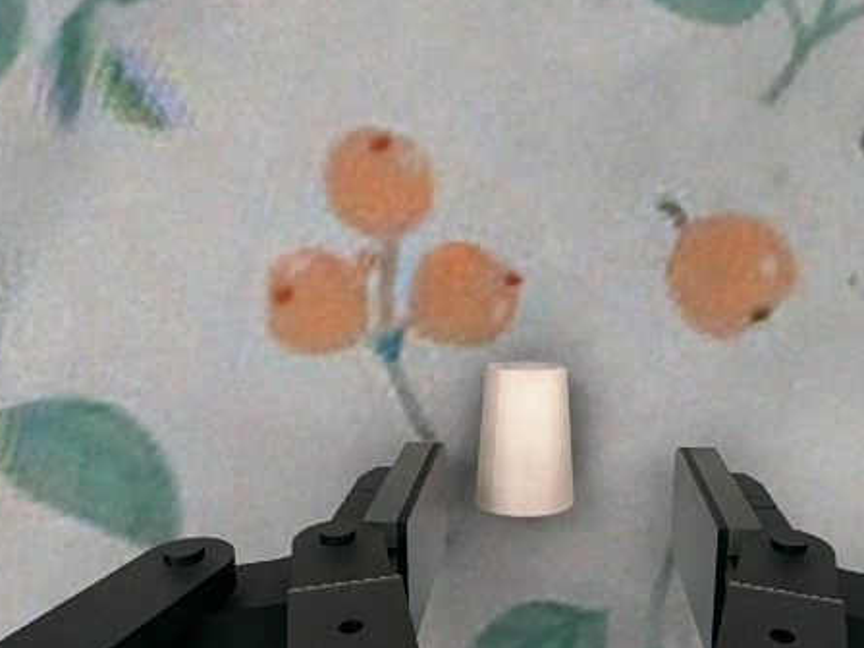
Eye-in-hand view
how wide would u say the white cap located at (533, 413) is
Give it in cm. 1.7 centimeters.
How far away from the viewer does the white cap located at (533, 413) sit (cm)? 15.2 centimeters.
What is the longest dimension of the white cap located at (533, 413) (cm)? 2.9 centimeters.
